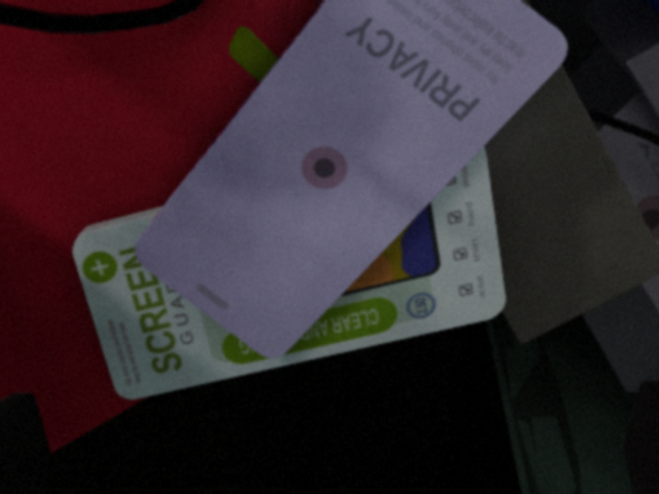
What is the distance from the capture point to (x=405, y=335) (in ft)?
0.917

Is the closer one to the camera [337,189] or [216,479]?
[337,189]

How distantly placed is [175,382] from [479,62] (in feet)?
0.544

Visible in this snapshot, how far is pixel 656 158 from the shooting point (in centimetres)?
66.1

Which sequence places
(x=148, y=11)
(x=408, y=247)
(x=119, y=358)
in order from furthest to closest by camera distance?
(x=119, y=358) > (x=408, y=247) > (x=148, y=11)

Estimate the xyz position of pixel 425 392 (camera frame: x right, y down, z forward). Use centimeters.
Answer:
(21.9, 33.3, 174.6)

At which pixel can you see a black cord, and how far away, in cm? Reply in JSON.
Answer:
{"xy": [98, 27], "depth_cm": 17.6}

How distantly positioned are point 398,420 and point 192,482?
56.3 cm

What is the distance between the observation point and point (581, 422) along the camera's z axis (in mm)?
1116

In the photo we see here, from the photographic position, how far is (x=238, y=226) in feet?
0.830

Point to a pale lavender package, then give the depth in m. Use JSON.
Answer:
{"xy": [304, 172], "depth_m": 0.242}

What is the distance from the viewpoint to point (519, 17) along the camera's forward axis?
0.213m

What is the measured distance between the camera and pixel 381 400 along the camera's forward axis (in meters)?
1.764

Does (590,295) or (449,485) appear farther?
(449,485)

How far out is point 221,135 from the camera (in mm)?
237

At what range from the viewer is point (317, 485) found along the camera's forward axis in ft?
6.325

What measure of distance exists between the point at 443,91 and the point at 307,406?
1.616 m

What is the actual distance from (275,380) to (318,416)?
5.71 inches

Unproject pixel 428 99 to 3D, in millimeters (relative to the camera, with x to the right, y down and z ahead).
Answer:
(29, -44, 227)
